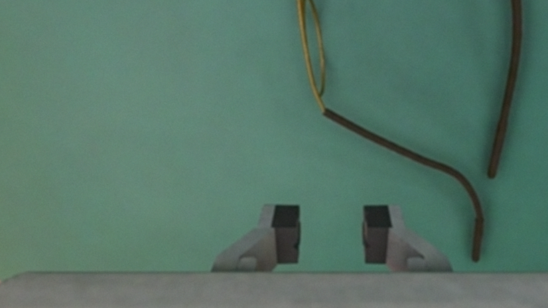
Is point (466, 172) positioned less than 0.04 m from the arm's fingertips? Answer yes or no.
No.

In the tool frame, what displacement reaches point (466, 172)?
Right by 0.079 m, down by 0.018 m, forward by 0.066 m.

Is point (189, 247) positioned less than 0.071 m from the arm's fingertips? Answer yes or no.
No.

